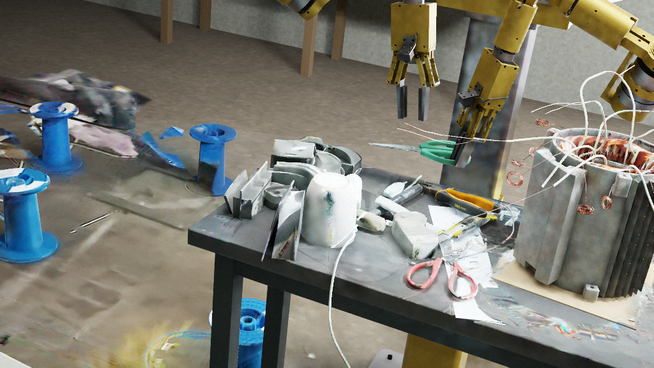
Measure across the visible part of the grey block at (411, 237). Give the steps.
Real size ≈ 5.5 cm
Edge pixels: (400, 245), (426, 228)
Apparent size = √((426 − 400)² + (245 − 228)²) = 31 px
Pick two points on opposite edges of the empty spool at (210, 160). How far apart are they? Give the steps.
Real size ≈ 34.2 cm
Edge pixels: (209, 196), (213, 124)
Apparent size = √((213 − 209)² + (196 − 124)²) = 72 px
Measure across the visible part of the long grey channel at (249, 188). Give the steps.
Real size ≈ 7.2 cm
Edge pixels: (235, 178), (263, 199)
Apparent size = √((263 − 235)² + (199 − 178)²) = 35 px
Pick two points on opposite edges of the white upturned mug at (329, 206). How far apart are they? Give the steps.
Real size ≈ 13.6 cm
Edge pixels: (326, 247), (333, 172)
Apparent size = √((333 − 326)² + (247 − 172)²) = 75 px
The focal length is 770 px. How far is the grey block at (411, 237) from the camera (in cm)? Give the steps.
Depth = focal length × real size / apparent size = 770 × 5.5 / 31 = 136.6 cm
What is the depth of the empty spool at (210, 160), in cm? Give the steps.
Depth = focal length × real size / apparent size = 770 × 34.2 / 72 = 365.8 cm
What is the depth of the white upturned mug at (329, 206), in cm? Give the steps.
Depth = focal length × real size / apparent size = 770 × 13.6 / 75 = 139.6 cm
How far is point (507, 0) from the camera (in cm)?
172.3
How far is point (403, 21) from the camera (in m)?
1.54
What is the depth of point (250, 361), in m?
2.24
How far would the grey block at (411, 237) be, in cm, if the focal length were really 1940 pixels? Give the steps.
Depth = focal length × real size / apparent size = 1940 × 5.5 / 31 = 344.2 cm
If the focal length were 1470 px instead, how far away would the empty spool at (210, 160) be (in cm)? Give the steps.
Depth = focal length × real size / apparent size = 1470 × 34.2 / 72 = 698.3 cm
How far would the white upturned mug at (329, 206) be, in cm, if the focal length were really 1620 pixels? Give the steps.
Depth = focal length × real size / apparent size = 1620 × 13.6 / 75 = 293.8 cm
